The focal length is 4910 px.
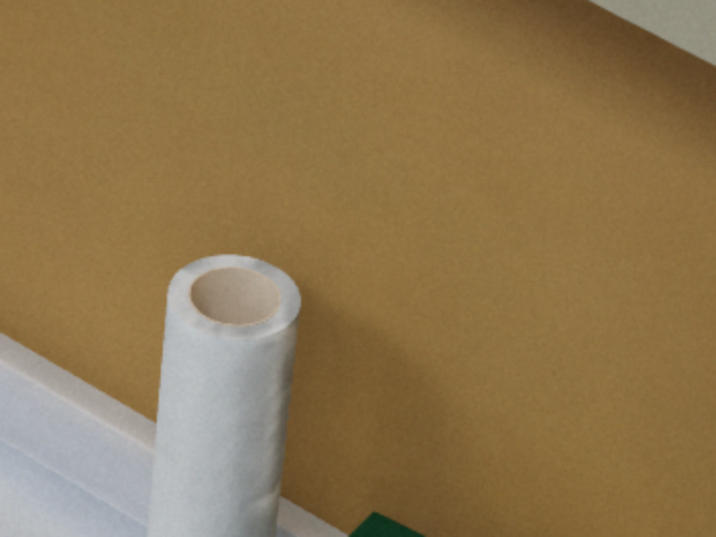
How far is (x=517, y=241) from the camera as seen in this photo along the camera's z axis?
2.14 meters

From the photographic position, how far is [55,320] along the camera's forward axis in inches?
93.38

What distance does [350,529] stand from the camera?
7.571 ft

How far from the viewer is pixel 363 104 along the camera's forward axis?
85.00 inches

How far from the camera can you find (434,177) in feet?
7.06

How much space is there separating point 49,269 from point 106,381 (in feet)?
0.20

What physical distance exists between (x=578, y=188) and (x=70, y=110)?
0.30 m

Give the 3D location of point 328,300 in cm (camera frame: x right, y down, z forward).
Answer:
(-1.3, 1.4, 223.7)

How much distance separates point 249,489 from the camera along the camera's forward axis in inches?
87.44

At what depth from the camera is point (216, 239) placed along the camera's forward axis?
2.27 meters

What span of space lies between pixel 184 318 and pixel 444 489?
0.536 ft

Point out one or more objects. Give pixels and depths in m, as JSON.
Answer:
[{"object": "white paper roll", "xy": [239, 424], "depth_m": 2.192}]

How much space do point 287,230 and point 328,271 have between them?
26 mm

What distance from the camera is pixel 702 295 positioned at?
6.834 feet

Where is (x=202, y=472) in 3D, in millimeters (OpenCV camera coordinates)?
(-70, 92, 2213)
